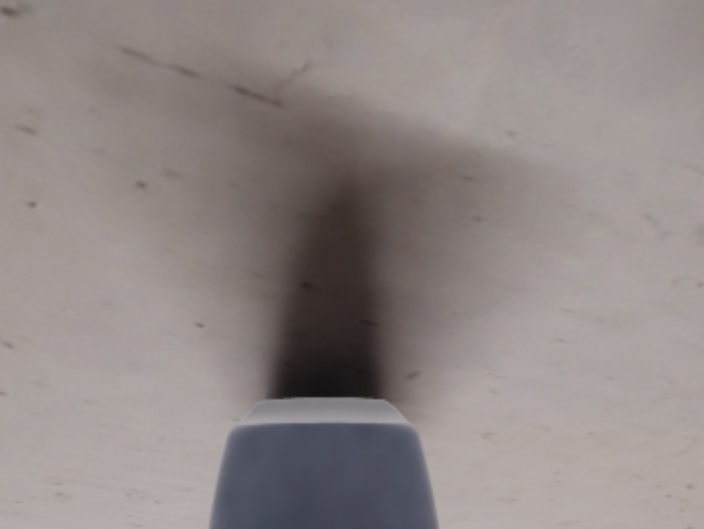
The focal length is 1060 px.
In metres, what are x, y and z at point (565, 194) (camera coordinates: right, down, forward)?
(0.024, -0.008, 0.120)

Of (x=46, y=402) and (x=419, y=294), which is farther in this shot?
(x=46, y=402)

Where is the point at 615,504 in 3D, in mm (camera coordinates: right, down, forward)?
(50, 45, 200)

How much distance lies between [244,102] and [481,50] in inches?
0.95

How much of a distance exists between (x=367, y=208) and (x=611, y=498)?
10.2cm

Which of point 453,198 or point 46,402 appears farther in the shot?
point 46,402

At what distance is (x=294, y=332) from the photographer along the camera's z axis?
14.5 centimetres

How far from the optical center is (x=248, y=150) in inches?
4.44

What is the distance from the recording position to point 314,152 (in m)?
0.11

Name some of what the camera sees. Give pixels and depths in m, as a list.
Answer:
- blue stapler [308, 510]: 0.108 m

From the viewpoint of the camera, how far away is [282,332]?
0.14 m

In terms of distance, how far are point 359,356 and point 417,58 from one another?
0.193 feet

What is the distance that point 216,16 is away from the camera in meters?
0.10

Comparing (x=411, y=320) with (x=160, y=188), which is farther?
(x=411, y=320)

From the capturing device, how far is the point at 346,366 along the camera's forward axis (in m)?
0.15

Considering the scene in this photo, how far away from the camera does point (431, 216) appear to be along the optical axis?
123mm

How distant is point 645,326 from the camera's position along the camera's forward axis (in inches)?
5.72

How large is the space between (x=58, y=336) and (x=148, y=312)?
14mm
